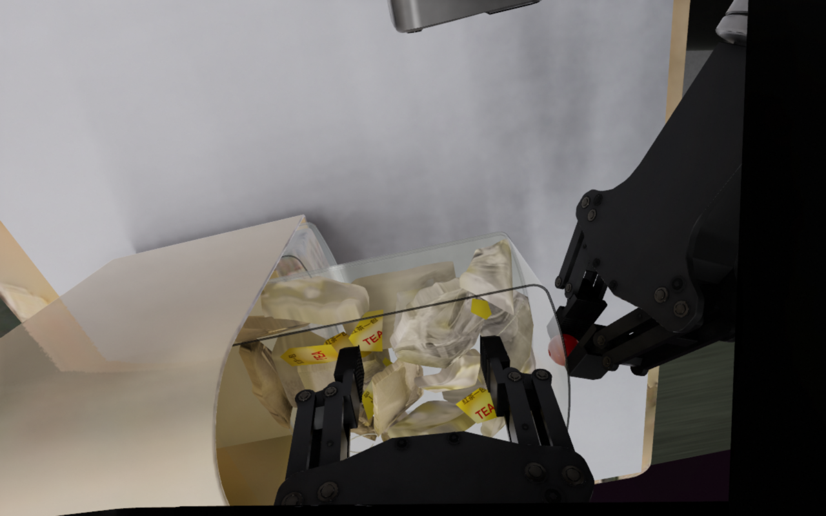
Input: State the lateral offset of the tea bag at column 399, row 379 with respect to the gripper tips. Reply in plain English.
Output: The off-center distance of the tea bag at column 399, row 379 from the gripper centerline is 1.0 centimeters left.
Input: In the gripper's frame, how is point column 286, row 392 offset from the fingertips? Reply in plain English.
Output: Using the gripper's own axes, the move from the fingertips to point column 286, row 392 is 7.7 centimeters left, 5.6 centimeters down and 3.3 centimeters forward.
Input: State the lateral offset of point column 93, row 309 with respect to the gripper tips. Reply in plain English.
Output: The off-center distance of point column 93, row 309 from the gripper centerline is 17.7 centimeters left.
